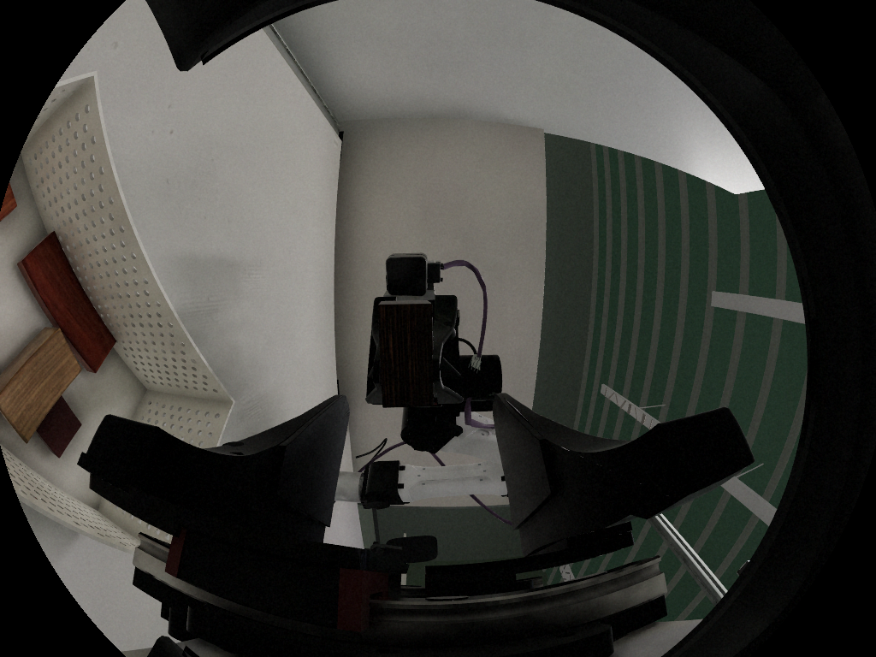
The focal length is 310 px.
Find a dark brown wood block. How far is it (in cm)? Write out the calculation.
Position in the image: (410, 368)
Opposite edges: (405, 300), (405, 406)
Apparent size = 406 - 300 = 106 px
Real size ≈ 6.0 cm
Depth = focal length * real size / apparent size = 310 * 6.0 / 106 = 17.5 cm
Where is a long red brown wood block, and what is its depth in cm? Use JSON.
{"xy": [98, 345], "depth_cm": 11.3}
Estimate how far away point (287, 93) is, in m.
0.344
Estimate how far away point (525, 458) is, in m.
0.099
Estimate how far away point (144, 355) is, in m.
0.141
